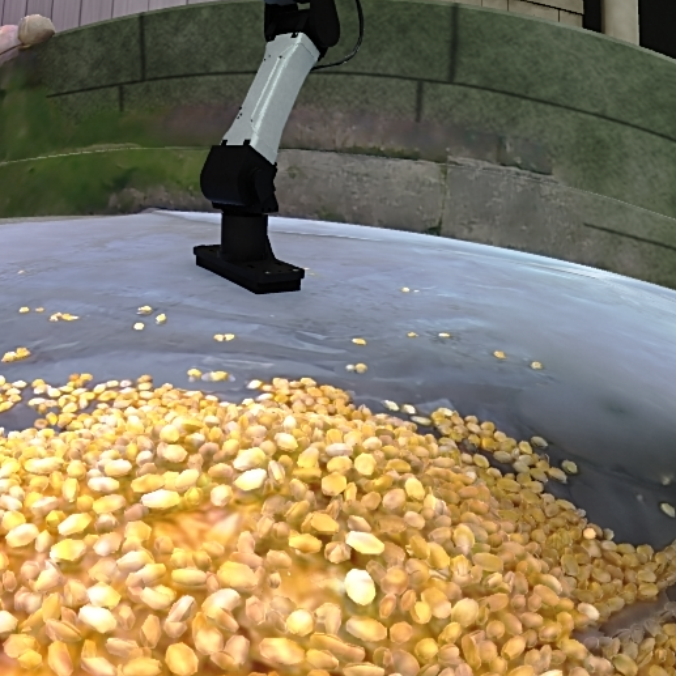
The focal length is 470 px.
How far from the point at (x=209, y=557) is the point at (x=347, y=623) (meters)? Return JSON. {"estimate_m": 0.045}
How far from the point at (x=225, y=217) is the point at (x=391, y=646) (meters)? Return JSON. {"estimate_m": 0.543}
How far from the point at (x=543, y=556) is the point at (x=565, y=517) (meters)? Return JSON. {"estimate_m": 0.036}
